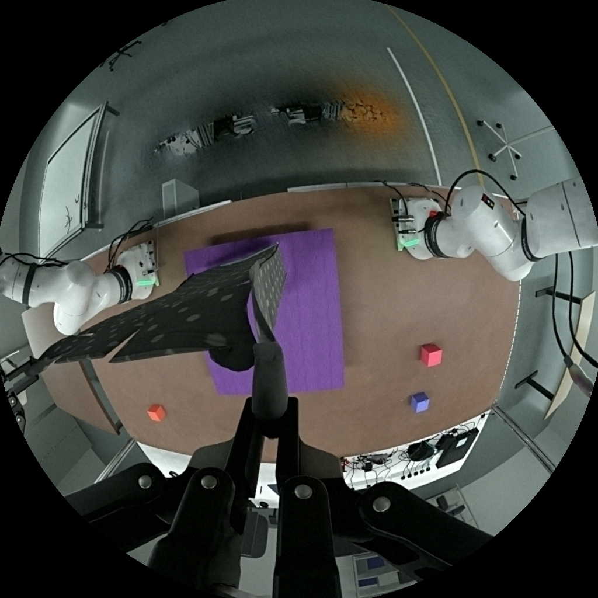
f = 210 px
Input: Check: the pinkish-red block near (428, 358) nearer than 1.5 meters to camera? (yes/no)
Output: yes
Input: For my depth test, please say which of the surface at (193, 134) and the surface at (482, 212) is the farther object.
Output: the surface at (193, 134)
Input: In this picture, how far from the camera is the surface at (462, 294)?
Output: 0.665 meters
Input: Looking at this photo, what's the depth of the surface at (449, 385)?
Output: 0.756 meters
Input: Is the surface at (156, 324) nearer than 0.2 meters to the camera or not? (yes/no)
Output: yes
